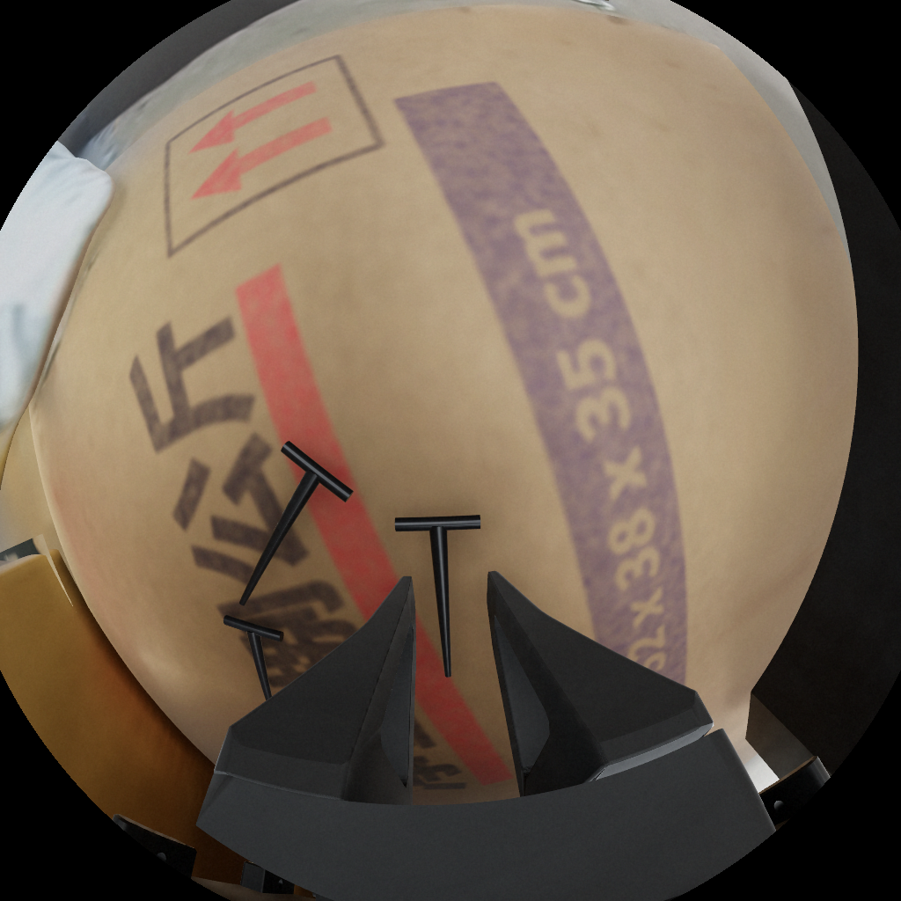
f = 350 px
Q1. Distance of the point at <624, 404> from the gripper fingertips? Answer in cm.
A1. 8.8

Q2. Determine the lateral and vertical displacement of the end effector required to align it with the black pin at <311, 466> in the tool frame. Answer in cm. Count right and down as positive.
A2. [-4.4, -3.6]

Q3. How far is the black pin at <311, 466> in front of your fingers, counting only the gripper's forward direction? Answer in cm.
A3. 1.7

Q4. Horizontal alignment with the point at <544, 198> requires moving which way, left or right?
A4. right

